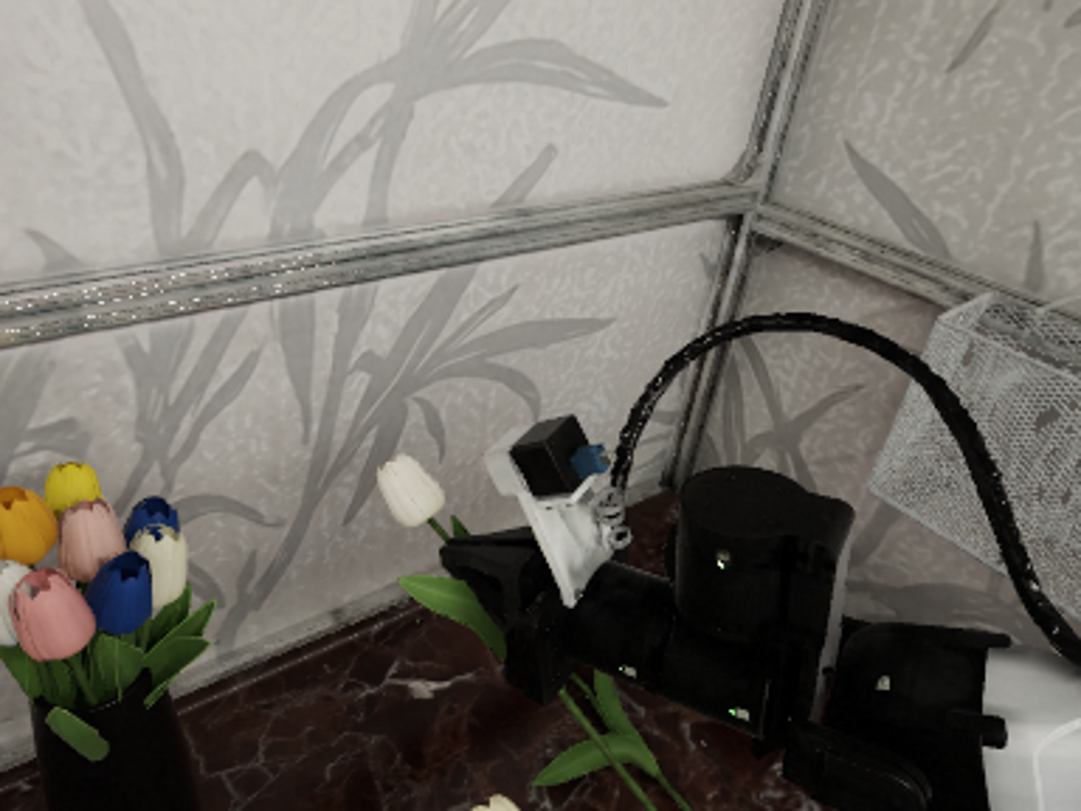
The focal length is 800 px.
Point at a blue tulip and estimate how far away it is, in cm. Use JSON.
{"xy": [125, 573], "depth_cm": 43.8}
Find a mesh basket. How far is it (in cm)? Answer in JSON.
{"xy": [961, 311], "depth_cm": 65.0}
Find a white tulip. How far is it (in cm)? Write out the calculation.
Pixel: (415, 497)
Opposite edges: (384, 464), (450, 538)
Size in the image = sqrt((450 - 384)^2 + (538 - 464)^2) = 99 px
Real size ≈ 6.2 cm
Distance from the camera = focal length * real size / size in the image = 800 * 6.2 / 99 = 50.1 cm
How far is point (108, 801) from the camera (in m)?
0.488
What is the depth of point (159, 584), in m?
0.441
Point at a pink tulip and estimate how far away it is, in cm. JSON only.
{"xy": [46, 615], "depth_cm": 38.6}
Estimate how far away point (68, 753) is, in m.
0.466
